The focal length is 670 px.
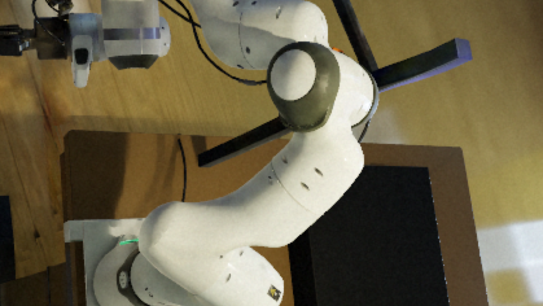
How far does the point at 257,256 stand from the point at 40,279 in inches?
28.95

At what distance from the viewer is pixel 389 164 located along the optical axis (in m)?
1.87

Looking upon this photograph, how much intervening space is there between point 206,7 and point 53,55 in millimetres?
331

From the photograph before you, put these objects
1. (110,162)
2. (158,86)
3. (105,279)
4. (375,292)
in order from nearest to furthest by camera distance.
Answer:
(105,279) → (110,162) → (375,292) → (158,86)

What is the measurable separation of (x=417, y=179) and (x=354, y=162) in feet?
2.98

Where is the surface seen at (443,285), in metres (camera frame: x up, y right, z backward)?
(-0.349, 0.453, -1.753)

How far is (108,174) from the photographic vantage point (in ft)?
4.58

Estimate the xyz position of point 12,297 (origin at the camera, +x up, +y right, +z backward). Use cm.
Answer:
(-37.7, -67.4, -176.7)

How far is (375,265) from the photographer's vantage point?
1635mm

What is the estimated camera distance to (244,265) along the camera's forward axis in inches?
40.20

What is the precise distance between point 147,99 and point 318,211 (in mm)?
1608

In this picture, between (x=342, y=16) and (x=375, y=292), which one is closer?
(x=342, y=16)

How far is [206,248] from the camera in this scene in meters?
0.97

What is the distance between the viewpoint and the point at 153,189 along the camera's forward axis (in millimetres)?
1446

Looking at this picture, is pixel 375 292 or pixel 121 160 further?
pixel 375 292

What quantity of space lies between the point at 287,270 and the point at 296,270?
0.03 meters

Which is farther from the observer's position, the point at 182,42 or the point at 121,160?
the point at 182,42

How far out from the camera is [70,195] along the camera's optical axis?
4.417 feet

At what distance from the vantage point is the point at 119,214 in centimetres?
139.0

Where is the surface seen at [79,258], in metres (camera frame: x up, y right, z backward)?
(-0.206, -0.374, -1.322)

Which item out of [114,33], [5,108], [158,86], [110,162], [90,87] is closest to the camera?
[114,33]

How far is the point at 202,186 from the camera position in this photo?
1.52 metres

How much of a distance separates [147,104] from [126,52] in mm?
1328
